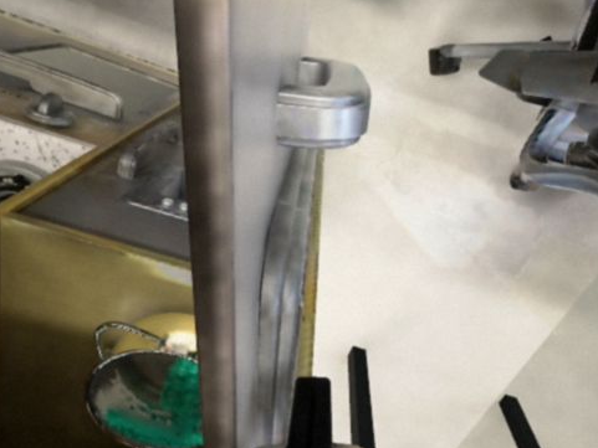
The z-distance from the camera to the door located at (251, 184) is 10.3 cm.
As the crow flies, point (384, 194) to the door located at (251, 184) is 106.2 cm.
The distance of point (420, 94) from point (354, 178) is about 25.7 cm.
The distance separating point (218, 166) and point (302, 78) is roughly 15.8 cm.
Point (218, 166) sits 8.0 cm from the camera.
The segment joining point (445, 346) and point (343, 44) has a length of 94.9 cm.
The distance between the lens and point (445, 346) is 134.4 cm.
From the lens, point (384, 194) is about 113.5 cm away.
